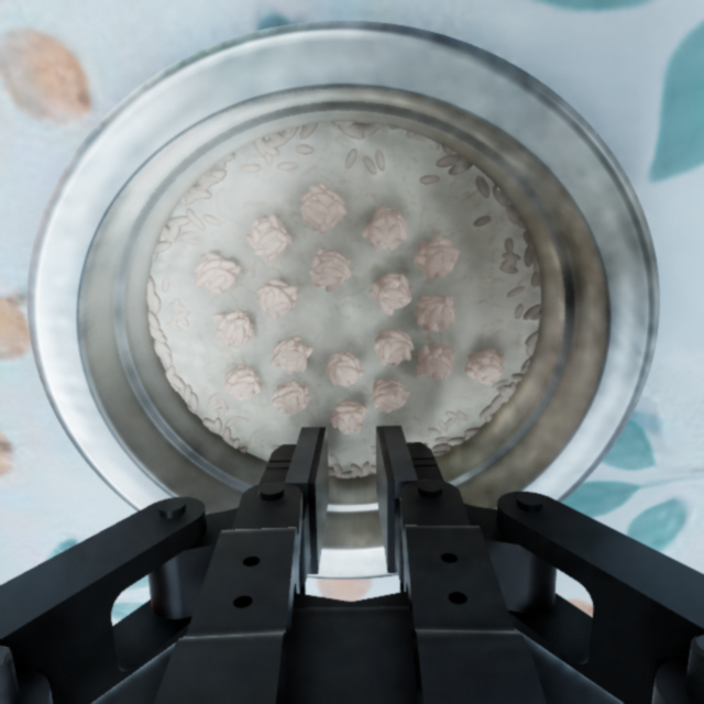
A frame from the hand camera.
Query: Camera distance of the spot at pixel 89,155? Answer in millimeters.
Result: 102 millimeters
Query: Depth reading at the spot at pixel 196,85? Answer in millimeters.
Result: 97 millimeters
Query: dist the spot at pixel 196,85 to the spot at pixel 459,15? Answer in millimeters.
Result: 65 millimeters
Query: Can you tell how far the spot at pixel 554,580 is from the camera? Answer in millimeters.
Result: 107 millimeters
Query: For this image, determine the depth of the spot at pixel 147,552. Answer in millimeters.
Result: 95 millimeters
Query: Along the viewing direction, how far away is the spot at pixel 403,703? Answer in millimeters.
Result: 65 millimeters
